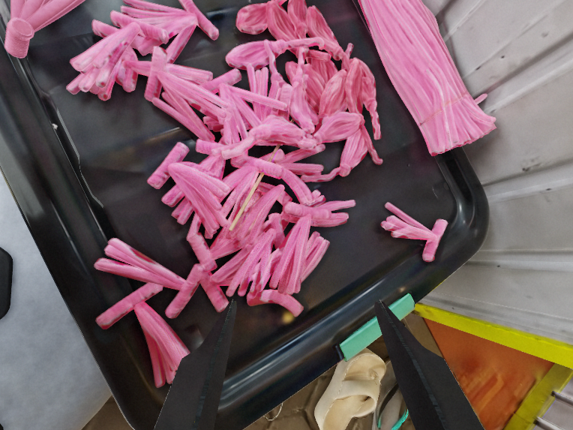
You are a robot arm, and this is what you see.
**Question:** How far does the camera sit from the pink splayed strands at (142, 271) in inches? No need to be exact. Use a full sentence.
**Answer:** The image puts the pink splayed strands at (142, 271) at a depth of 8 inches.

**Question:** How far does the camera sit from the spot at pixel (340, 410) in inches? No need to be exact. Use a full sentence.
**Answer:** The image puts the spot at pixel (340, 410) at a depth of 23 inches.

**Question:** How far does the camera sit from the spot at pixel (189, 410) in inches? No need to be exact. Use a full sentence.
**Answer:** The image puts the spot at pixel (189, 410) at a depth of 3 inches.

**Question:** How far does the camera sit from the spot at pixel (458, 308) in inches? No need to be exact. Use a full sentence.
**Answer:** The image puts the spot at pixel (458, 308) at a depth of 19 inches.

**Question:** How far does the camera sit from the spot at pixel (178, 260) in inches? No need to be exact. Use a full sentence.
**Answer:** The image puts the spot at pixel (178, 260) at a depth of 9 inches.

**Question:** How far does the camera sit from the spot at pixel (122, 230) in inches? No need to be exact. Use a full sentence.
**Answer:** The image puts the spot at pixel (122, 230) at a depth of 8 inches.

